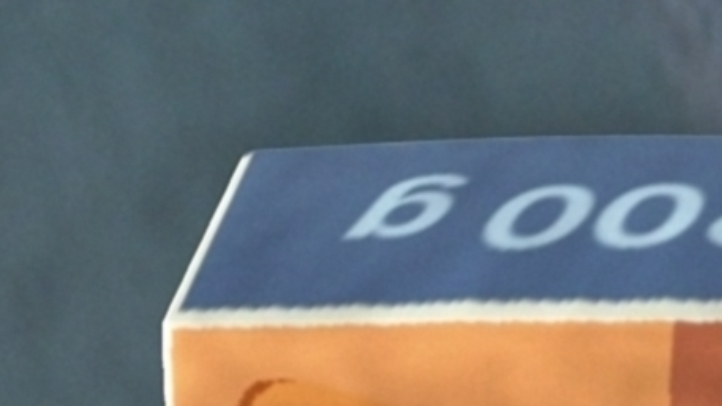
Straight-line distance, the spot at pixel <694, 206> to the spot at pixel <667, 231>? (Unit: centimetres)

approximately 0.7 cm

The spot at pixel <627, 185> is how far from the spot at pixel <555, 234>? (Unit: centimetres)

approximately 1.4 cm

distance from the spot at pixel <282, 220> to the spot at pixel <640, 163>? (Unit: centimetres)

approximately 4.2 cm

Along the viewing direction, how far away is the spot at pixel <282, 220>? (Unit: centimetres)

approximately 17.9 cm

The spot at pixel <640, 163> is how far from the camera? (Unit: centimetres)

approximately 18.1 cm

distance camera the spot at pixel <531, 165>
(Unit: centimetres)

approximately 18.4 cm

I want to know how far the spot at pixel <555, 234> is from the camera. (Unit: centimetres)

approximately 16.6 cm

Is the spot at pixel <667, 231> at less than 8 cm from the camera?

nope

